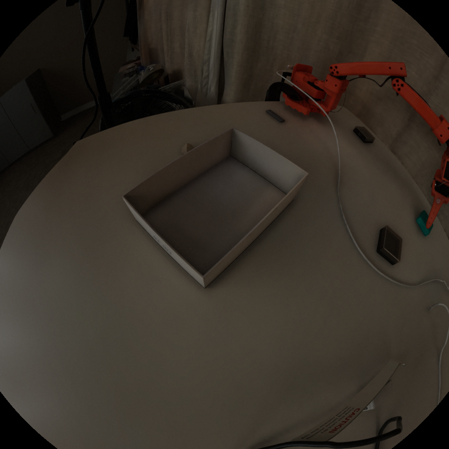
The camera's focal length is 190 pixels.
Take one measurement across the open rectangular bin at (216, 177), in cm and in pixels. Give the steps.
Physical size ≈ 12.1 cm
Edge pixels: (180, 156), (260, 235)
Size in the image = √((260 - 180)² + (235 - 156)²) = 112 px
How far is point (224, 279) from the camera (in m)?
0.19
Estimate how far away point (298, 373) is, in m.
0.14
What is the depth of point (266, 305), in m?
0.18
